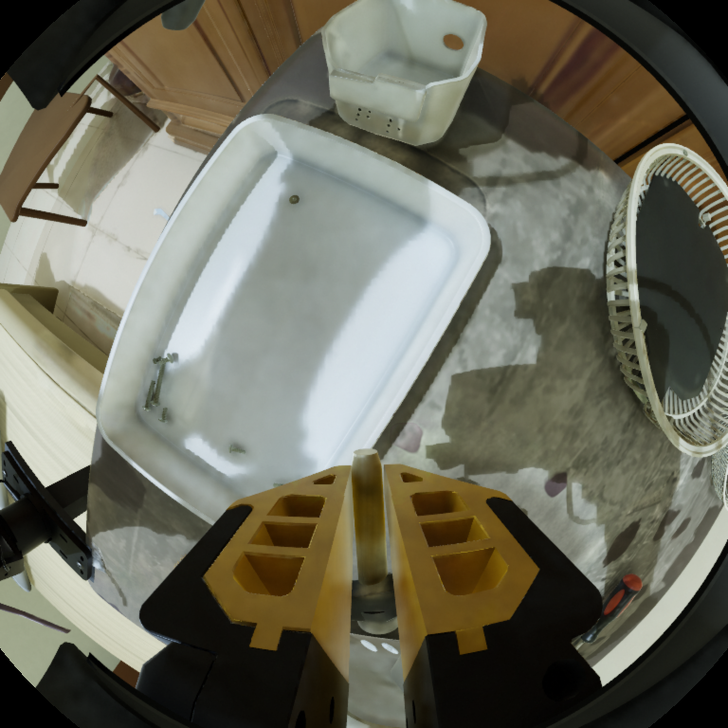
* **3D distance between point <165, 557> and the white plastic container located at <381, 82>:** 39.6 cm
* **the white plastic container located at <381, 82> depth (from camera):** 11.8 cm
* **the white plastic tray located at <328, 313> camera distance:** 19.3 cm
